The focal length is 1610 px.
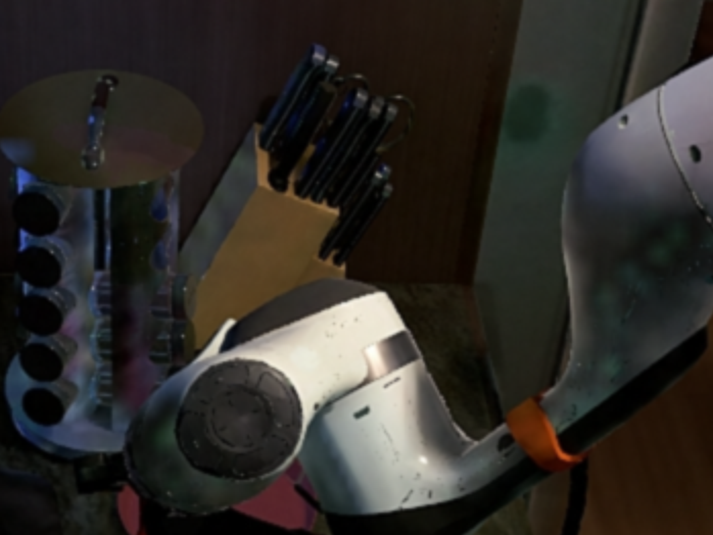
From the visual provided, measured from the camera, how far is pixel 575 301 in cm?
87.3

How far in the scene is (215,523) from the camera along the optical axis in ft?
3.415

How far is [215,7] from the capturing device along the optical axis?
1579mm

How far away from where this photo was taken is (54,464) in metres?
1.532

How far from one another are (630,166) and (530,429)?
0.162 metres

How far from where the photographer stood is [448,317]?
1767 mm

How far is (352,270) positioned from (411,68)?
26.1 cm

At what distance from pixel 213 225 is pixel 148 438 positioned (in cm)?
72.8

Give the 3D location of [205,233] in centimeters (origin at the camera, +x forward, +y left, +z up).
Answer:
(166.2, 15.6, 3.5)

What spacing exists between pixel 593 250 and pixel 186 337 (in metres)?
0.733

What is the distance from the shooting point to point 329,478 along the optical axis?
3.115ft

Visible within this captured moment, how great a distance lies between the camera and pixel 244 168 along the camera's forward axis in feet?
5.296

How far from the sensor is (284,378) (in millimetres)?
895

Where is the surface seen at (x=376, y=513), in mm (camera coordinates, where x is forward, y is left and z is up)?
(936, -12, -143)
